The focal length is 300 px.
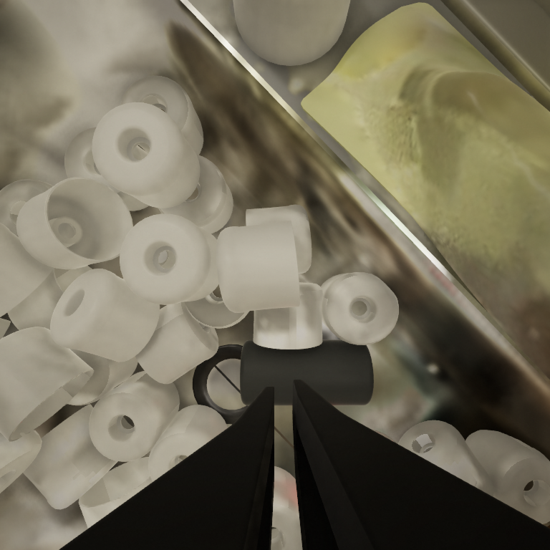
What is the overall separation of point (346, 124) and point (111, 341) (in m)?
0.197

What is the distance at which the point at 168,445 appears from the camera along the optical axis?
0.232m

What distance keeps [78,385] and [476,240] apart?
10.93 inches

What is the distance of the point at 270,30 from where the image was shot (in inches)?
5.29

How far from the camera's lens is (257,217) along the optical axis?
0.751 feet

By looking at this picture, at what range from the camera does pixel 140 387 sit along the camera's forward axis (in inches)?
9.53

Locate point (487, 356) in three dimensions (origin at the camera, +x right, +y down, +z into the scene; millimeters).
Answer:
(131, 50, 185)

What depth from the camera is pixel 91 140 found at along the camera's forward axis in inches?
9.05

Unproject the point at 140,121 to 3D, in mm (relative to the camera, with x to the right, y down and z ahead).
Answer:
(-82, -93, 182)

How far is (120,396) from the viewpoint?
23.2cm

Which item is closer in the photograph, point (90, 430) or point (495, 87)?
point (495, 87)

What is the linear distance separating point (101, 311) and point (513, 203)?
217 mm

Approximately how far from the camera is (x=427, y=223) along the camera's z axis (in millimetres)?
148

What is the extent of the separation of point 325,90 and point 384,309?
154 millimetres

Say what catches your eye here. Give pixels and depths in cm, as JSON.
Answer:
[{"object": "pale yellow sheet", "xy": [453, 175], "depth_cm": 12.2}, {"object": "thick white cylinder", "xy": [133, 399], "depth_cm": 23.2}]

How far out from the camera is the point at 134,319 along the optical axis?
20.9 cm

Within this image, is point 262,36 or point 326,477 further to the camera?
point 262,36
